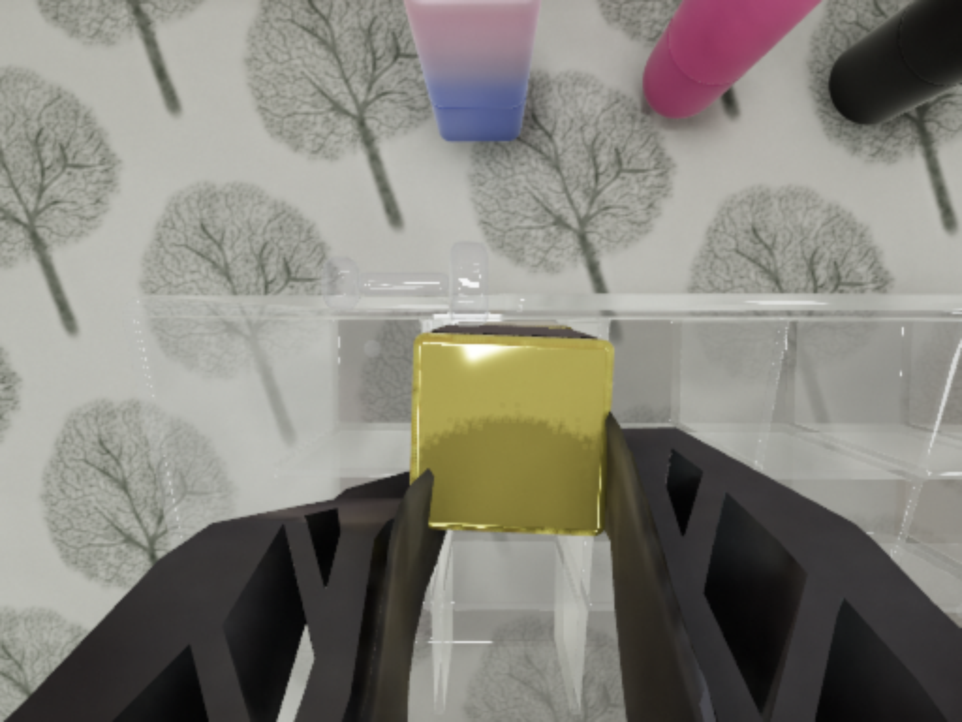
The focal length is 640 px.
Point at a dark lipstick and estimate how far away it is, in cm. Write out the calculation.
Position in the image: (880, 87)
Edges: (863, 35), (904, 112)
Size in the image = √((904 - 863)² + (112 - 35)²) = 87 px
Real size ≈ 2.0 cm
Depth = focal length · real size / size in the image = 640 · 2.0 / 87 = 14.7 cm
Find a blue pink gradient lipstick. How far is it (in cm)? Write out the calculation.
Position in the image: (506, 130)
Edges: (436, 122), (522, 119)
Size in the image = √((522 - 436)² + (122 - 119)²) = 86 px
Real size ≈ 2.0 cm
Depth = focal length · real size / size in the image = 640 · 2.0 / 86 = 14.9 cm
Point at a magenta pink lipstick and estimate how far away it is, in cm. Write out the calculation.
Position in the image: (667, 85)
Edges: (650, 53), (709, 105)
Size in the image = √((709 - 650)² + (105 - 53)²) = 79 px
Real size ≈ 1.8 cm
Depth = focal length · real size / size in the image = 640 · 1.8 / 79 = 14.6 cm
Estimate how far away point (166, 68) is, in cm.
16.1
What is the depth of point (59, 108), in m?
0.16
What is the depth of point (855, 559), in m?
0.05
